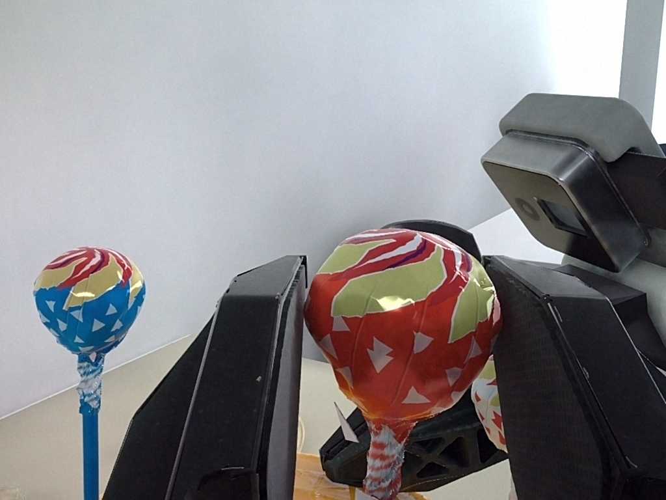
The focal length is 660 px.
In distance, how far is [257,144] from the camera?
1047 millimetres

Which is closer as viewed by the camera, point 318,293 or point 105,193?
point 318,293

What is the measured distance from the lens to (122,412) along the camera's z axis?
0.71 metres

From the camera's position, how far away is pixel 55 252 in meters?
0.75

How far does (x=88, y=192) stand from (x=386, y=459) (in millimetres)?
750

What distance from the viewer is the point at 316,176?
3.961ft

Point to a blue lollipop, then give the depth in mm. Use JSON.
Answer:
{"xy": [73, 303], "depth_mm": 142}

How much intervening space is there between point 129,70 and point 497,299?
803 mm

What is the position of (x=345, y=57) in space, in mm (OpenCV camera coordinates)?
(23, -365, 1249)

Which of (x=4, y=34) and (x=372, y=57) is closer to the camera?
(x=4, y=34)

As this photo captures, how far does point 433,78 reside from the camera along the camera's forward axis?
1.62m

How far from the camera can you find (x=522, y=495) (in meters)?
0.08

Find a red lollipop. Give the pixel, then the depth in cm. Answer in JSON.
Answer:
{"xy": [373, 308], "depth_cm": 8.2}

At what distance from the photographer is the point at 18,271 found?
71.0cm

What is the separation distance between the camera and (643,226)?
0.19 meters

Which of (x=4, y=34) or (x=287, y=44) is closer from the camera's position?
(x=4, y=34)

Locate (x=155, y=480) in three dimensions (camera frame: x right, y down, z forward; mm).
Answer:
(-17, 22, 62)

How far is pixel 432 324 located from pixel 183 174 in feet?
2.84

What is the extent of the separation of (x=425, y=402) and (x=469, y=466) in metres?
0.12
